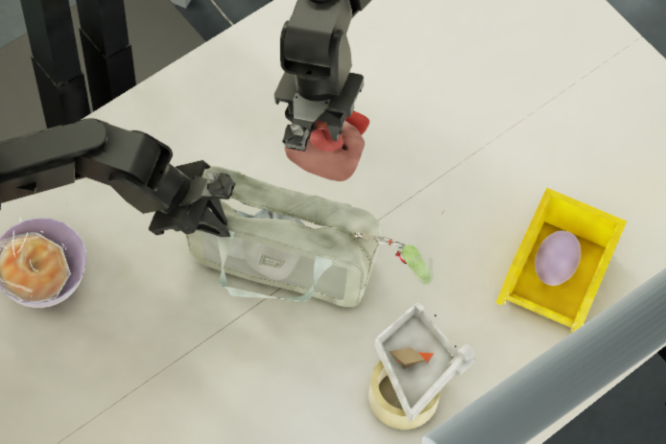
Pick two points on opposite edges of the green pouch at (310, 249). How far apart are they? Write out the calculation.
Real size: about 14.8 cm
Endpoints: (296, 300), (326, 198)
Size in pixels = sqrt((326 - 296)^2 + (300 - 198)^2) = 106 px
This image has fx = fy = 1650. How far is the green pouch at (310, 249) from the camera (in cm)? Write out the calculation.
Distance = focal length * real size / size in pixels = 1650 * 14.8 / 106 = 230.4 cm
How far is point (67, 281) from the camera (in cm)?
230.9
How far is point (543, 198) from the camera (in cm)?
234.1
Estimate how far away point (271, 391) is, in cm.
225.9
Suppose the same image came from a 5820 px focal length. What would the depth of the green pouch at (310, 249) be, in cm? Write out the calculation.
Distance = focal length * real size / size in pixels = 5820 * 14.8 / 106 = 812.6 cm
